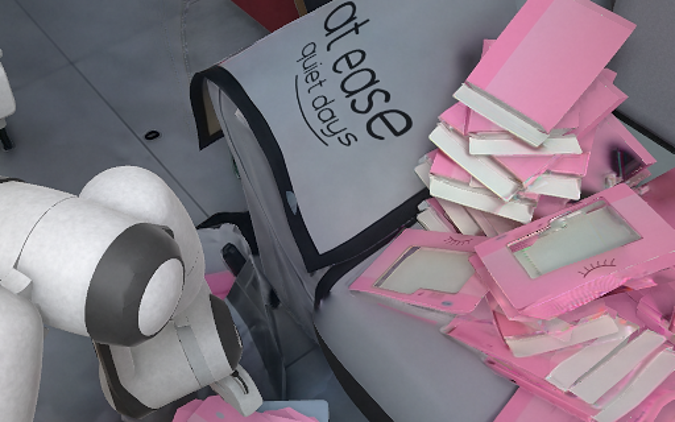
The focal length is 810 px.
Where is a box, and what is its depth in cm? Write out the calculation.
Position in the image: (608, 219)
Edges: (499, 288), (660, 217)
Apparent size = √((660 - 499)² + (288 - 217)²) = 176 px
Real size ≈ 23.8 cm
Depth = focal length · real size / apparent size = 810 · 23.8 / 176 = 109.5 cm
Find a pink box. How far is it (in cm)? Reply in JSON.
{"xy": [189, 412], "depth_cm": 131.4}
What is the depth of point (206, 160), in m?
2.086
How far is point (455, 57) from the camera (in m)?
1.306
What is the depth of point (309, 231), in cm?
125.0
